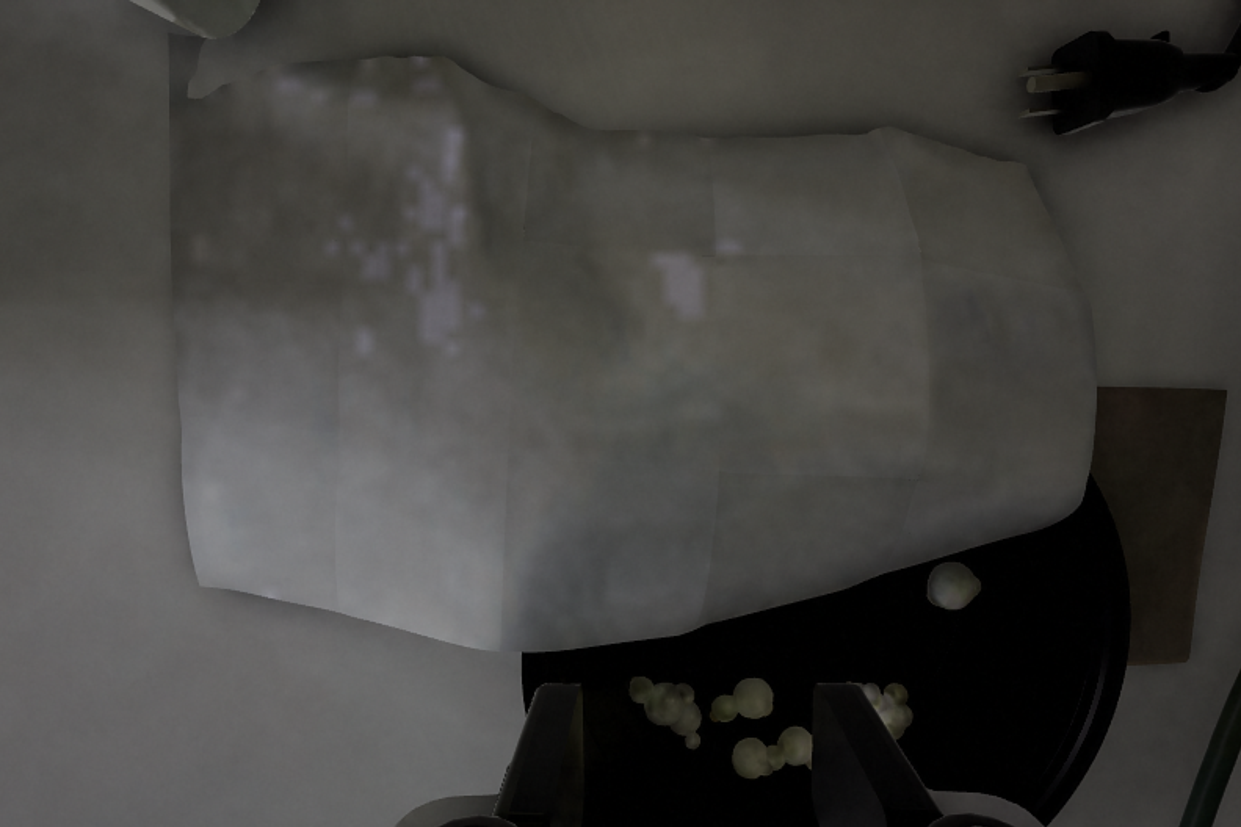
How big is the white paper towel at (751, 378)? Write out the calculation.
Actual size ≈ 27.7 cm
Edges: (173, 328), (1096, 408)
Apparent size = √((1096 − 173)² + (408 − 328)²) = 926 px
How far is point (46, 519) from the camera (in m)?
0.249
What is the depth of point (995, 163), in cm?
25.1
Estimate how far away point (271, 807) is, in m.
0.272
